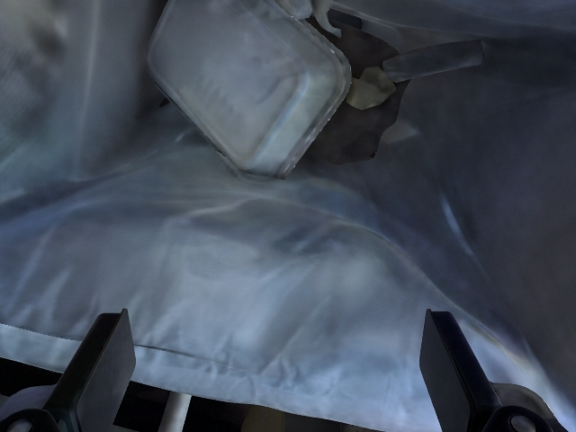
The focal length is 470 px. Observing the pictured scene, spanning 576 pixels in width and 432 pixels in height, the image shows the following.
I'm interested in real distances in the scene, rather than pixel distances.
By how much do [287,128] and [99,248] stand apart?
0.23m

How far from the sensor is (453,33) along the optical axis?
0.43 meters

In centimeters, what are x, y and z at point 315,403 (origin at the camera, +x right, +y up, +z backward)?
(1.6, -10.9, -27.4)

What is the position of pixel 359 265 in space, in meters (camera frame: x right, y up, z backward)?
(0.046, -0.032, -0.299)

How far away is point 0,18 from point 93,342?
0.22 metres

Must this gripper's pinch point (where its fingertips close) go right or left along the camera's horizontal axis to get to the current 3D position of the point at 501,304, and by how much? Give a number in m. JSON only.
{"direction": "right", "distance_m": 0.149}

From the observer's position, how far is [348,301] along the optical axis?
0.29m

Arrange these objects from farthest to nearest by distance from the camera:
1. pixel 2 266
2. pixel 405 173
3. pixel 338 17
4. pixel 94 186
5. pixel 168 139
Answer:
pixel 338 17
pixel 168 139
pixel 405 173
pixel 94 186
pixel 2 266

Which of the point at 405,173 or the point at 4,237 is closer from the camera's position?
the point at 4,237

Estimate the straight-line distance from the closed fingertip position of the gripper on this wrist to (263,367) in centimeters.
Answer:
13.0

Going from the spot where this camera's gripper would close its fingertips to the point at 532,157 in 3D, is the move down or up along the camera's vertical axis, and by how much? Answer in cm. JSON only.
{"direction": "up", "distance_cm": 7.0}

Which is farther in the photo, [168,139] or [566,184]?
[168,139]

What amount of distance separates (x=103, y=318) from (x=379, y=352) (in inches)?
7.38

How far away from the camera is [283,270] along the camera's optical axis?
28.4 cm

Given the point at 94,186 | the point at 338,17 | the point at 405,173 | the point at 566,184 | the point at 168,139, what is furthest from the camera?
the point at 338,17

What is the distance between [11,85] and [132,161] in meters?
0.19

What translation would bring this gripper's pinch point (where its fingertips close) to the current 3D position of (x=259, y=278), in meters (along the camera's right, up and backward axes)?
(-0.013, -0.007, -0.127)

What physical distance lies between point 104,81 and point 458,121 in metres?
0.32

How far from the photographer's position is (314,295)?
0.28 metres

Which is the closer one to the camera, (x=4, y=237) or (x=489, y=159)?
(x=4, y=237)

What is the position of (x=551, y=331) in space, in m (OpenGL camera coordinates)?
(0.166, -0.073, -0.295)

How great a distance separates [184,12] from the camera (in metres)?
0.48

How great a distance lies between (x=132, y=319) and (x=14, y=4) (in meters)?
0.18

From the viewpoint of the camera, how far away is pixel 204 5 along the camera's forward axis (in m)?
0.46

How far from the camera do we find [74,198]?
0.34m

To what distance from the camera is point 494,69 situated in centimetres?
36.5

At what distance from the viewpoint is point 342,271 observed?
294 mm
